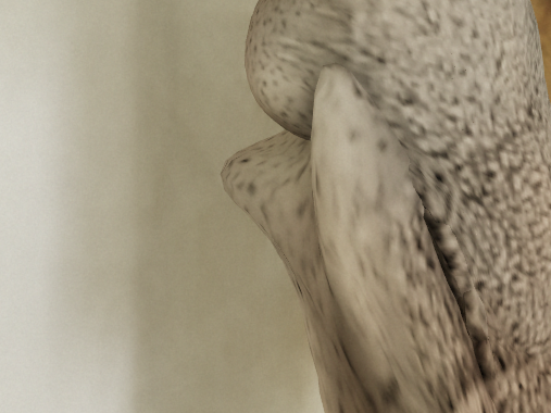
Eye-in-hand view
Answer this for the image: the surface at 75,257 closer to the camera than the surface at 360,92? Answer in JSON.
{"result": false}
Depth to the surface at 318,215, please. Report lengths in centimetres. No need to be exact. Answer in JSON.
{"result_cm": 12}
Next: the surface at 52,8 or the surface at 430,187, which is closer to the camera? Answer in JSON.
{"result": "surface at 430,187"}
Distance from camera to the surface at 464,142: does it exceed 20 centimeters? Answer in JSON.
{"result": false}
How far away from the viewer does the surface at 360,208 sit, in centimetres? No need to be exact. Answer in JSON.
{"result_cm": 12}
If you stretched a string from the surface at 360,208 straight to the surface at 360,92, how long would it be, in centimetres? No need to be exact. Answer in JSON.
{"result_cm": 2}
